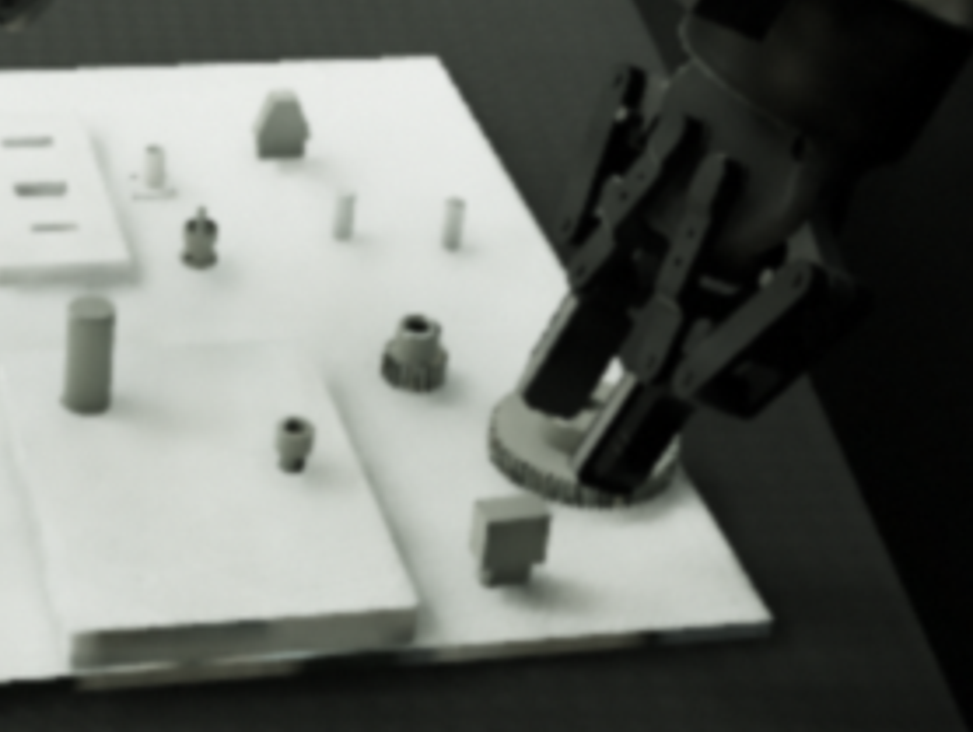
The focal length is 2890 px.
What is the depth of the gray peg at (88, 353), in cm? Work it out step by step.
Real size ≈ 3.9 cm
Edge pixels: (85, 416), (92, 298)
Apparent size = √((92 − 85)² + (416 − 298)²) = 118 px
Depth = focal length × real size / apparent size = 2890 × 3.9 / 118 = 95.5 cm
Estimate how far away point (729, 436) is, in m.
0.986
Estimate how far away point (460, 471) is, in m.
0.945
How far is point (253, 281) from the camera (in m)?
1.044
